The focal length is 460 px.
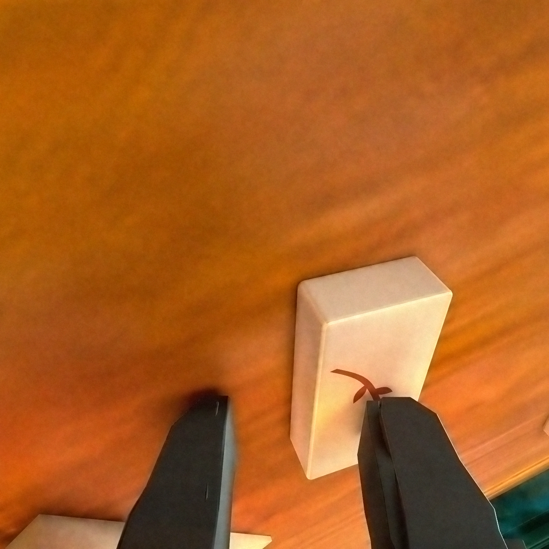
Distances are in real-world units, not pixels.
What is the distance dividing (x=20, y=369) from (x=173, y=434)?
1.25 inches

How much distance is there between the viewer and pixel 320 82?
0.074 m

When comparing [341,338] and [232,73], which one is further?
[341,338]

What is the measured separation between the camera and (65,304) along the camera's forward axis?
0.272 feet

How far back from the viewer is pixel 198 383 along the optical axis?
10.8 centimetres

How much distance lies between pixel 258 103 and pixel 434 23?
0.032 metres

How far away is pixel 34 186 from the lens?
0.069m

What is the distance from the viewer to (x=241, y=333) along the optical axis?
103mm

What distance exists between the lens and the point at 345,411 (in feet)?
0.362

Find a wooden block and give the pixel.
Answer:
(357, 342)

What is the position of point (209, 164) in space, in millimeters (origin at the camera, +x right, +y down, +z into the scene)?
(-11, -18, 76)

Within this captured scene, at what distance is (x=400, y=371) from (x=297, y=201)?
0.049 meters

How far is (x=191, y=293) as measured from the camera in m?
0.091

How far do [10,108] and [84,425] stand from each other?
7.0cm

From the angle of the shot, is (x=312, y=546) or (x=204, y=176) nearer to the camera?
(x=204, y=176)

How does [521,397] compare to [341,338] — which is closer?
[341,338]

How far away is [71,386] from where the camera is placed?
95 mm

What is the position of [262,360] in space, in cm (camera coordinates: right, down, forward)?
(-0.3, 2.1, 11.1)
